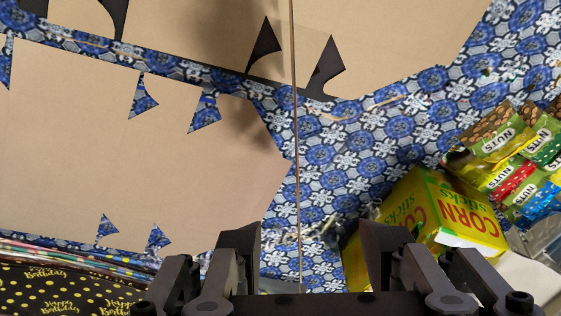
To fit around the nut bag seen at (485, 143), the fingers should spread 72 millimetres.
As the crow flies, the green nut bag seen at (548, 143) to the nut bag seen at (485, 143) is 75 millimetres.
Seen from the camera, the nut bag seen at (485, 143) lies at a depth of 723 millimetres.
